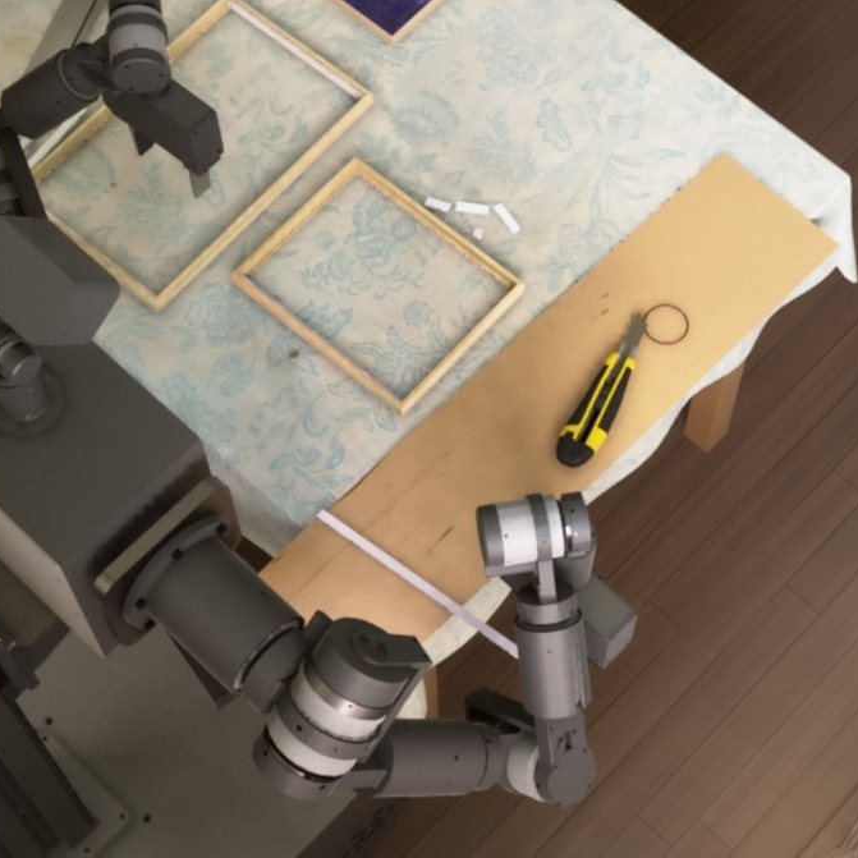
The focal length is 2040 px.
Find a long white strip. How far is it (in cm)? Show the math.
Location: (425, 585)
Opposite edges: (319, 512), (504, 643)
Apparent size = √((504 − 319)² + (643 − 512)²) = 227 px
True size ≈ 26.0 cm
Depth = focal length × true size ÷ apparent size = 2040 × 26.0 ÷ 227 = 233.7 cm
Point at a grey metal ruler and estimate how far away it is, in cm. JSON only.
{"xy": [77, 28], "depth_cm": 261.6}
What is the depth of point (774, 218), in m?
2.510
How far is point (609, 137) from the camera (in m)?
2.563
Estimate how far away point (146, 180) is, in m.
2.522
